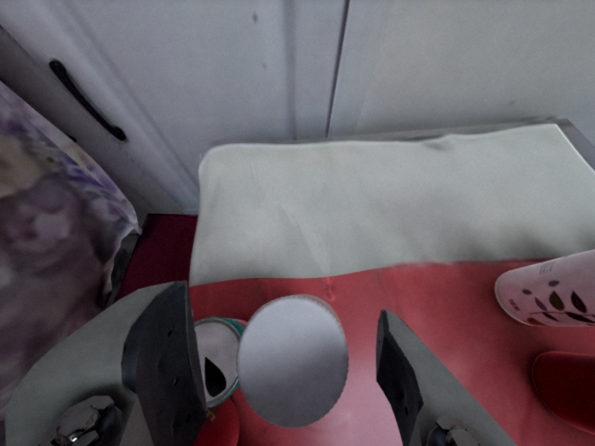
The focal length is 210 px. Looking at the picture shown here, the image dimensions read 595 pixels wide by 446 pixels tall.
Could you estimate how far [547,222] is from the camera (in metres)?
0.33

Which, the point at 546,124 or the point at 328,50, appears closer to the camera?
the point at 328,50

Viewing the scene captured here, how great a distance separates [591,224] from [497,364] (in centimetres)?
27.9

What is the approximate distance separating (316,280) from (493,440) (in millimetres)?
244

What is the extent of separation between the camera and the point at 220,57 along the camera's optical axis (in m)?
0.31

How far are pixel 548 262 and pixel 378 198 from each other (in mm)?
196

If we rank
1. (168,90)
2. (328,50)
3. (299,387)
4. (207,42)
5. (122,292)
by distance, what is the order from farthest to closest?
(122,292), (168,90), (328,50), (207,42), (299,387)

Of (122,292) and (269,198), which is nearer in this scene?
(269,198)

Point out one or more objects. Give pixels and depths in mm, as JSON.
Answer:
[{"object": "bottle", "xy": [569, 295], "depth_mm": 198}]

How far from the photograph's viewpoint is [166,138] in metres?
0.42

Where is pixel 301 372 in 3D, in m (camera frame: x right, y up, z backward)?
(0.001, -0.051, -0.074)

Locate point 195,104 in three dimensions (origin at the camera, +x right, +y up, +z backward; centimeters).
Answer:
(-17.3, 20.3, -36.6)

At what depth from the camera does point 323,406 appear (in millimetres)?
70

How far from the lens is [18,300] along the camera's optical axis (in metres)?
0.28

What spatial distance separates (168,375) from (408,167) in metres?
0.41

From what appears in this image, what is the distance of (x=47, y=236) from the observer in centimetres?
35.6

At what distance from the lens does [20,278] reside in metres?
0.29

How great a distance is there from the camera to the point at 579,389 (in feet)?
0.64
